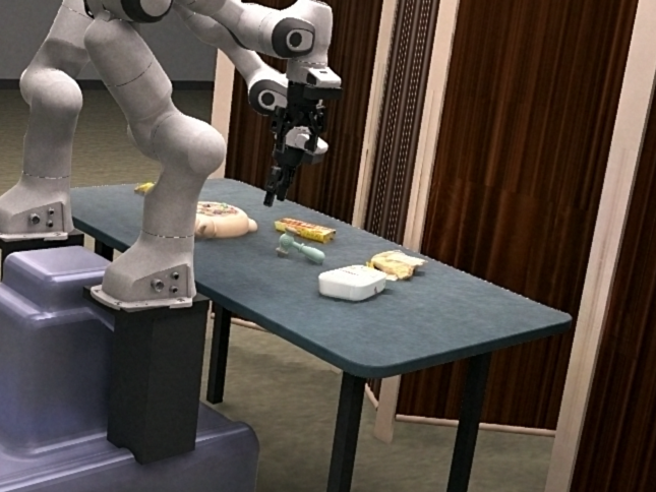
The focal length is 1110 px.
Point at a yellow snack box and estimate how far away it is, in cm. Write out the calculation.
Location: (325, 233)
Opposite edges: (274, 223), (334, 238)
Size in pixels = sqrt((334 - 274)^2 + (238 - 223)^2) = 62 px
True size ≈ 16.7 cm
Depth = focal length * true size / size in pixels = 1110 * 16.7 / 62 = 299.0 cm
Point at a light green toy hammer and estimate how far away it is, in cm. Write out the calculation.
Location: (314, 254)
Opposite edges: (279, 238), (324, 254)
Size in pixels = sqrt((324 - 279)^2 + (254 - 238)^2) = 48 px
True size ≈ 12.1 cm
Depth = focal length * true size / size in pixels = 1110 * 12.1 / 48 = 279.8 cm
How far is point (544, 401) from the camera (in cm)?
352.8
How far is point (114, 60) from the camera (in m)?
2.078
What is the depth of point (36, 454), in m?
2.389
